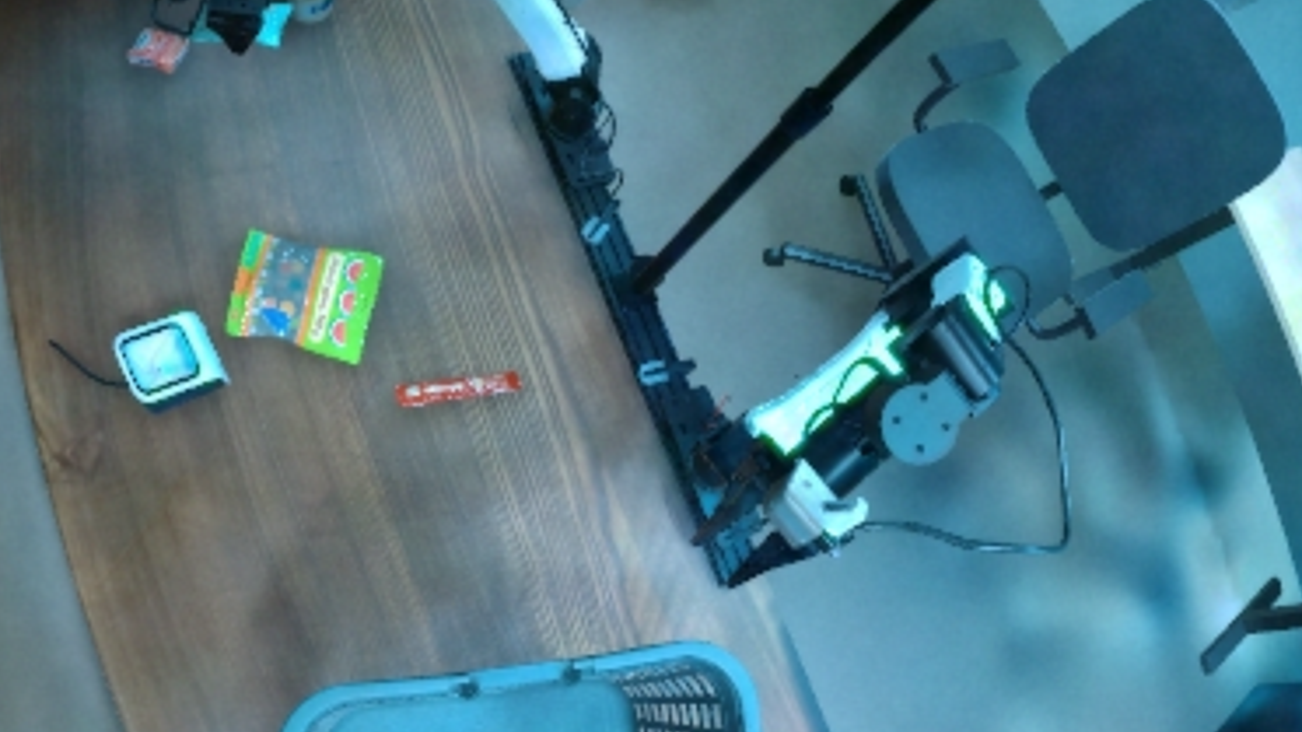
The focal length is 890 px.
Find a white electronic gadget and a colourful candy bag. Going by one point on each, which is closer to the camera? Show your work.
White electronic gadget: at (187, 355), depth ≈ 91.1 cm
Colourful candy bag: at (327, 285), depth ≈ 100.7 cm
Depths: 91.1 < 100.7
Closer to the camera: white electronic gadget
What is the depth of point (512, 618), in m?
1.02
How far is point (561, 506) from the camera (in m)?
1.08
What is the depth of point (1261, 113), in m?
1.40
